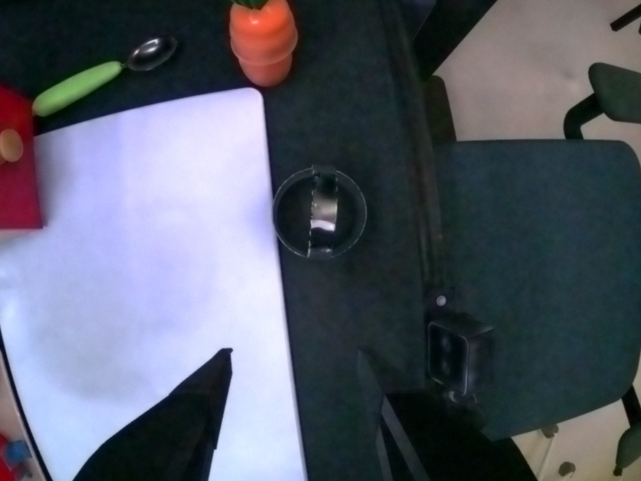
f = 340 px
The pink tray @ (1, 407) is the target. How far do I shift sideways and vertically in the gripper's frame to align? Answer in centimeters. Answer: 31.1 cm left and 18.3 cm down
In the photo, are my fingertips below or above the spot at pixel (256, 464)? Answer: Above
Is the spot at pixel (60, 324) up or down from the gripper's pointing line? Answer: Down
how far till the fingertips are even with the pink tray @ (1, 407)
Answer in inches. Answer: 0.9 in
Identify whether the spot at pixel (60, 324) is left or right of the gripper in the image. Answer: Left
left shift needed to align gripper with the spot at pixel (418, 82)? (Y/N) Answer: N
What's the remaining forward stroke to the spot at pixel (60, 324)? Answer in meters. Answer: 0.077 m
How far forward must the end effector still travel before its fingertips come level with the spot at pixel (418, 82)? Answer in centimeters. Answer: 17.8 cm
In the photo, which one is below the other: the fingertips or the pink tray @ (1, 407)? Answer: The pink tray @ (1, 407)
